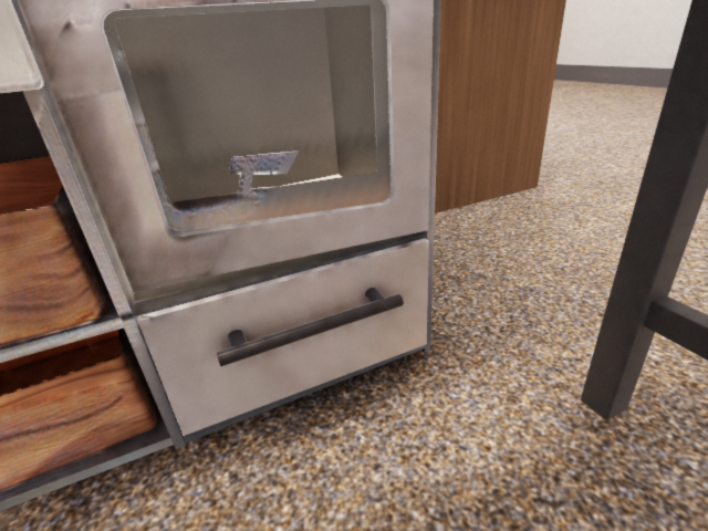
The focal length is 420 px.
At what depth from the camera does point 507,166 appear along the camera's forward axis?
3.403 feet

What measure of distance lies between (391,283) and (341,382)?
153 millimetres

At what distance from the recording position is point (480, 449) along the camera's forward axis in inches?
17.40

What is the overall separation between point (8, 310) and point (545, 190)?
1.108 metres

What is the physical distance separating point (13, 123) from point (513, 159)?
97.3 centimetres

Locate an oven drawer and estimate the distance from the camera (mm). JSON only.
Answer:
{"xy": [249, 335], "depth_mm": 434}

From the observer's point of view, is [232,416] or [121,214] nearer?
[121,214]

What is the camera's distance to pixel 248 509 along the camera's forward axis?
1.320 feet

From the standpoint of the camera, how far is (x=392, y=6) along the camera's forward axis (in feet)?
1.177

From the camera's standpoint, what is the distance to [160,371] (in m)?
0.408

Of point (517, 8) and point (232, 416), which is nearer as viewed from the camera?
point (232, 416)

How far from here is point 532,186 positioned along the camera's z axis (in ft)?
3.624

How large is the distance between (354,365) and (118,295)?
0.274m

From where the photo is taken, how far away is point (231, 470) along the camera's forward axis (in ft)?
1.442

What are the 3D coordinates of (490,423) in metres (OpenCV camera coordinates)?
(0.154, 0.178, 0.470)

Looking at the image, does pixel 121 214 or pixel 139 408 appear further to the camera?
pixel 139 408

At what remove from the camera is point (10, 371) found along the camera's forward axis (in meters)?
0.567

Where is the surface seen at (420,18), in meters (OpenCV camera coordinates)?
(0.060, -0.220, 0.371)
